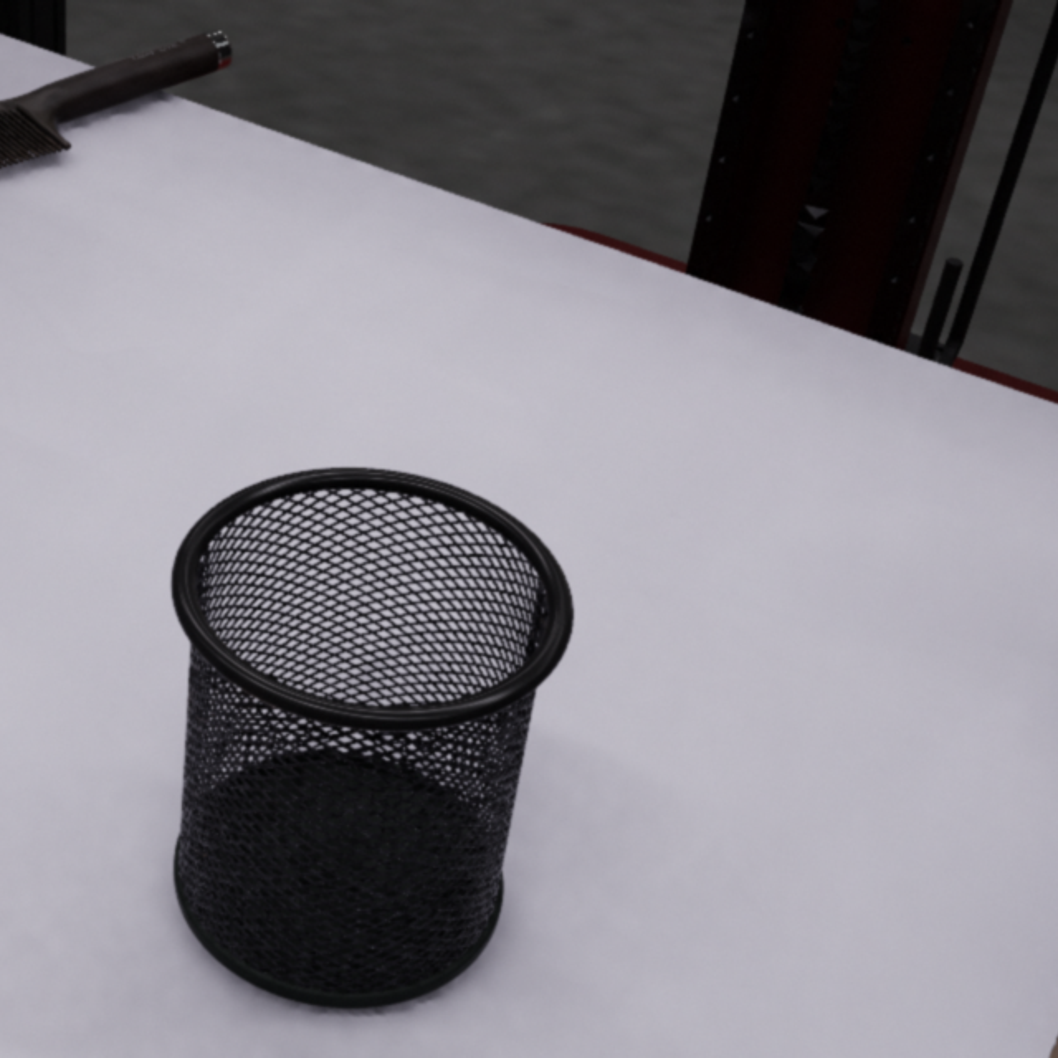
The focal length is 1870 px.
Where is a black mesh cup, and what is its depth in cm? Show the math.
Pixel: (357, 840)
Opposite edges: (371, 468), (371, 1007)
Apparent size = 1007 - 468 = 539 px
Physical size ≈ 12.9 cm
Distance from the camera = focal length · physical size / apparent size = 1870 · 12.9 / 539 = 44.8 cm
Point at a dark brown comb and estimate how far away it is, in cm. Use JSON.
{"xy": [7, 126], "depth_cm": 80.7}
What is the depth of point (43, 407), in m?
0.65
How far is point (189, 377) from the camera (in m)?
0.67
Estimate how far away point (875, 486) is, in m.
0.64
